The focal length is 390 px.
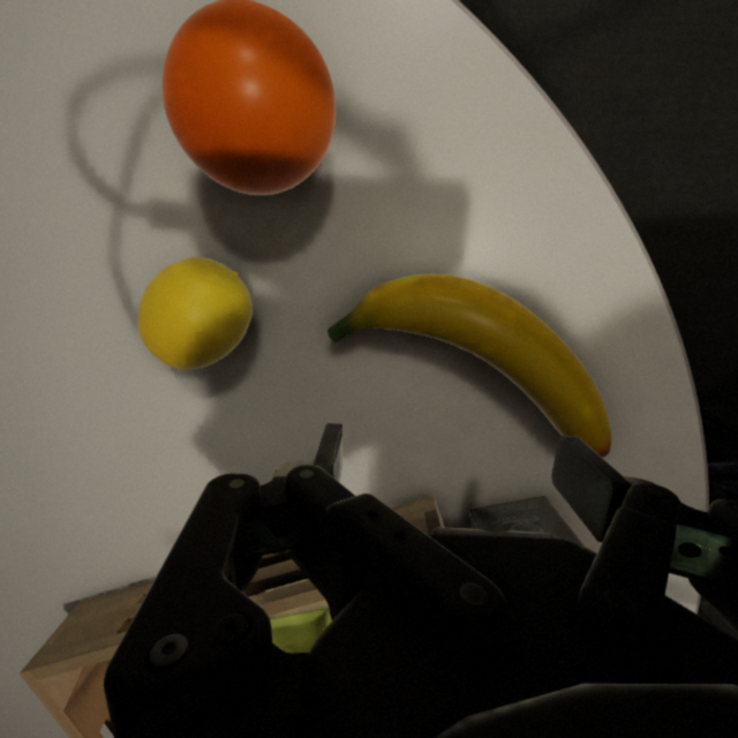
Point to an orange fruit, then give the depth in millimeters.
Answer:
(224, 83), 143 millimeters

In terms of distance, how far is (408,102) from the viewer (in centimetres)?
20.5

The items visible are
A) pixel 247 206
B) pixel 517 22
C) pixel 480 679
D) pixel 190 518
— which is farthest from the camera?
pixel 517 22

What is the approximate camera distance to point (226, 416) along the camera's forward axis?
25.5 centimetres

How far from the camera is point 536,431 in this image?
0.256 m

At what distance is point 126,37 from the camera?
0.199 meters

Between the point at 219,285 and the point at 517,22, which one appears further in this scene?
the point at 517,22

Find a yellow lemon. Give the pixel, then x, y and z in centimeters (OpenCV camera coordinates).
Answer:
[190, 305], at (-8.4, -3.0, 18.3)

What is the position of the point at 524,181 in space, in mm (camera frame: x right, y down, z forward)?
(86, -103, 215)

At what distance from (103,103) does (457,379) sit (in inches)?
9.83

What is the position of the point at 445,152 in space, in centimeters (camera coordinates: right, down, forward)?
(4.2, -11.7, 21.2)

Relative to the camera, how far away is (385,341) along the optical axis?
240 mm

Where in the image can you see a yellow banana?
(516,326)

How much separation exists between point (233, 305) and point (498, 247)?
150 mm

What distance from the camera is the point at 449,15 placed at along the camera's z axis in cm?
19.5

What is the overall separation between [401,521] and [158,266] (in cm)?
21.6

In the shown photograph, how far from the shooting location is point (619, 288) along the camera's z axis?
23.0 cm

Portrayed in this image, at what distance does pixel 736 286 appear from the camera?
0.939 meters

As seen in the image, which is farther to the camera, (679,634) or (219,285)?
(219,285)

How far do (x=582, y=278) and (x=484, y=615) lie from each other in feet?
0.712
